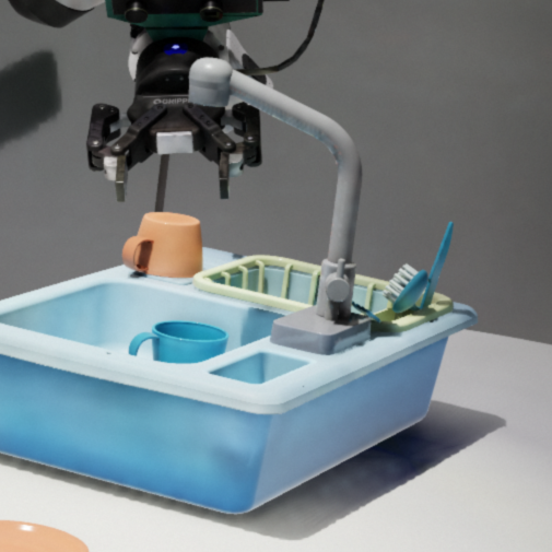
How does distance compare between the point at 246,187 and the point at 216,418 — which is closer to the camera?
the point at 216,418

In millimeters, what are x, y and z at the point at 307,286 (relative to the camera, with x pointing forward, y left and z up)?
(2047, -26, -9)

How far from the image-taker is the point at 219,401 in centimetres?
167.9

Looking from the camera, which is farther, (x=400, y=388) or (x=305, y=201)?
(x=305, y=201)

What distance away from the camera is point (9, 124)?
8.954ft

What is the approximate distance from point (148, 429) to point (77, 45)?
1041mm

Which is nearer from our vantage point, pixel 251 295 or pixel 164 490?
pixel 164 490

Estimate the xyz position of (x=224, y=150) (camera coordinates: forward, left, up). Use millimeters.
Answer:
(2055, 42, 104)

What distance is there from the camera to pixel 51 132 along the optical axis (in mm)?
2721

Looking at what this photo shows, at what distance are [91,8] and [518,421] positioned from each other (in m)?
0.533

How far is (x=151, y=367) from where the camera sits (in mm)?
1705

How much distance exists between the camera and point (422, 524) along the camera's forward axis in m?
1.762

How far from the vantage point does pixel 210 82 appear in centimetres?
179.8

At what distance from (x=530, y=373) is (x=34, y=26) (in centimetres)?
77.4

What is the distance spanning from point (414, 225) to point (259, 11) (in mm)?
599

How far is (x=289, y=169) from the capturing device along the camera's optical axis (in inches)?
105.27

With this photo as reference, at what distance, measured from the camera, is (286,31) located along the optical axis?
264.5 centimetres
